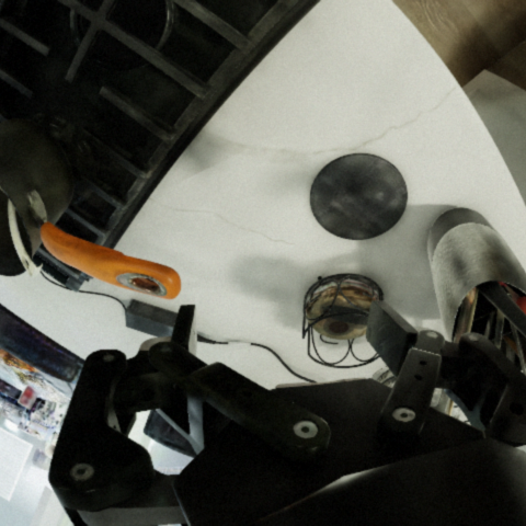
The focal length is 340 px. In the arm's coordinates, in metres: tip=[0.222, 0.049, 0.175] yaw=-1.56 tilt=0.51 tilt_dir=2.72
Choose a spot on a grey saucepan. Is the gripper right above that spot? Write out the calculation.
Grey saucepan: pixel (18, 147)
Going straight down, the gripper lands at: (297, 142)
Offset right in the image ≈ -0.275 m
Offset up in the image ≈ 0.019 m
Image right, in the arm's axes = (cos(yaw), sin(yaw)) = (cos(-1.56), sin(-1.56)) = (0.011, -1.000)
Image up, in the arm's axes = (-sin(yaw), cos(yaw)) = (1.000, 0.011)
Move = offset right × image right + offset up × image up = -0.275 × (0.011, -1.000) + 0.019 × (1.000, 0.011) = (0.016, 0.275) m
Goal = tip + move = (0.222, 0.049) + (0.016, 0.275) = (0.238, 0.324) m
Length of the move = √(0.016² + 0.275²) = 0.275 m
Lined up (within 0.02 m)? 0.275 ≥ 0.02, so no
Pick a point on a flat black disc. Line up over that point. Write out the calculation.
Flat black disc: pixel (350, 212)
Going straight down, the gripper lands at: (297, 142)
Offset right in the image ≈ 0.070 m
Offset up in the image ≈ -0.071 m
Image right, in the arm's axes = (cos(yaw), sin(yaw)) = (cos(-1.56), sin(-1.56)) = (0.011, -1.000)
Image up, in the arm's axes = (-sin(yaw), cos(yaw)) = (1.000, 0.011)
Move = offset right × image right + offset up × image up = 0.070 × (0.011, -1.000) + (-0.071) × (1.000, 0.011) = (-0.070, -0.071) m
Goal = tip + move = (0.222, 0.049) + (-0.070, -0.071) = (0.152, -0.022) m
Length of the move = √((-0.070)² + (-0.071)²) = 0.100 m
Already lined up (within 0.02 m)? 0.100 ≥ 0.02, so no
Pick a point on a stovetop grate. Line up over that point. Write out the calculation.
Stovetop grate: pixel (104, 22)
Going straight down, the gripper lands at: (297, 142)
Offset right in the image ≈ -0.184 m
Offset up in the image ≈ 0.127 m
Image right, in the arm's axes = (cos(yaw), sin(yaw)) = (cos(-1.56), sin(-1.56)) = (0.011, -1.000)
Image up, in the arm's axes = (-sin(yaw), cos(yaw)) = (1.000, 0.011)
Move = offset right × image right + offset up × image up = -0.184 × (0.011, -1.000) + 0.127 × (1.000, 0.011) = (0.125, 0.185) m
Goal = tip + move = (0.222, 0.049) + (0.125, 0.185) = (0.347, 0.234) m
Length of the move = √(0.125² + 0.185²) = 0.223 m
Already lined up (within 0.02 m)? 0.223 ≥ 0.02, so no
